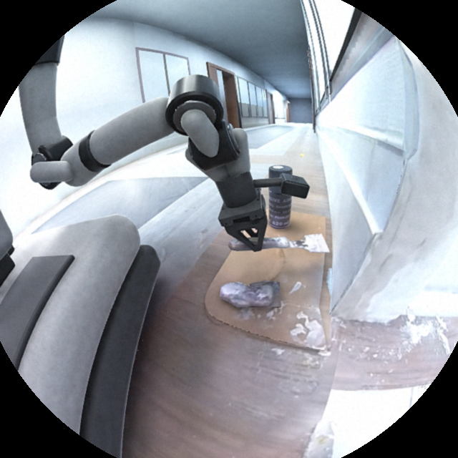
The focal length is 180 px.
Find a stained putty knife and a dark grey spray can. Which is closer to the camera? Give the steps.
Stained putty knife: at (277, 242), depth ≈ 31.8 cm
Dark grey spray can: at (283, 201), depth ≈ 42.4 cm
Comparison: 31.8 < 42.4
Closer: stained putty knife
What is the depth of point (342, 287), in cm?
22.5
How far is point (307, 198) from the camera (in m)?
0.617
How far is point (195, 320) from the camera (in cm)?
28.4
